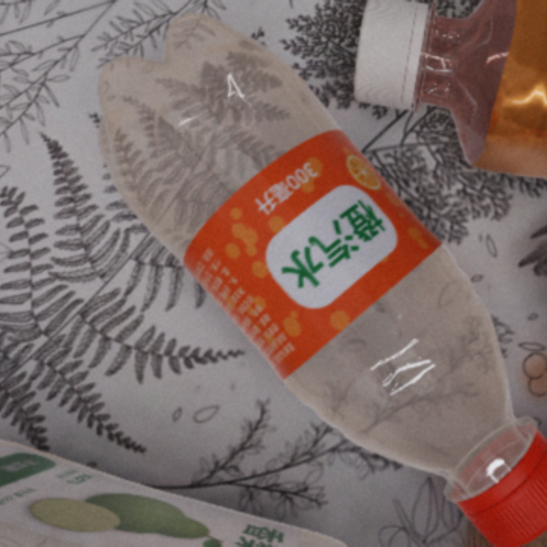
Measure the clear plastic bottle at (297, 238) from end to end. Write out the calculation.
Actual size ≈ 14.2 cm
Endpoints: (142, 57), (513, 490)
Size in the image = √((513 - 142)² + (490 - 57)²) = 570 px
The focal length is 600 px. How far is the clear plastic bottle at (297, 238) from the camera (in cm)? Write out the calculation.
Distance from the camera = focal length · actual size / size in the image = 600 · 14.2 / 570 = 14.9 cm
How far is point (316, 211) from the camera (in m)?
0.14
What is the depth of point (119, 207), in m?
0.20
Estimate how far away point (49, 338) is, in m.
0.20
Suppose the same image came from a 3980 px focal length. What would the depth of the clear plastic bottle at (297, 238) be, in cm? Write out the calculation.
Distance from the camera = focal length · actual size / size in the image = 3980 · 14.2 / 570 = 99.2 cm
